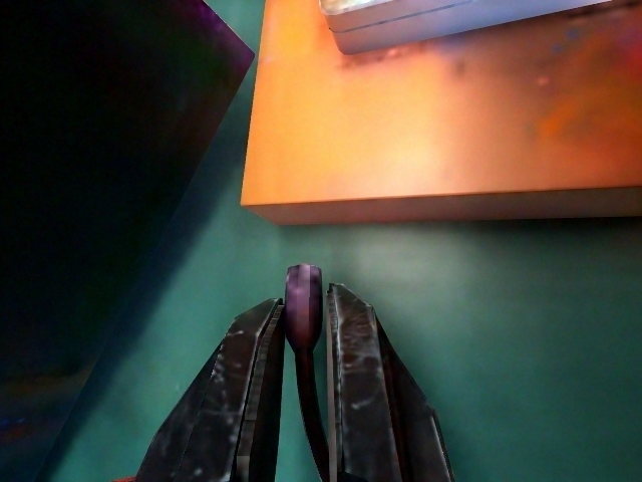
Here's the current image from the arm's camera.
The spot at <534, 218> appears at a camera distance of 0.092 metres.
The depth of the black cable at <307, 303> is 0.083 metres.
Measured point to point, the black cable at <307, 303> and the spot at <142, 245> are 0.061 metres apart.
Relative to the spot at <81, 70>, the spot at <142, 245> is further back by 0.033 metres.
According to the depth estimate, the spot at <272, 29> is 0.111 metres from the camera.
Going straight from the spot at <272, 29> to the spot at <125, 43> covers 0.045 metres.
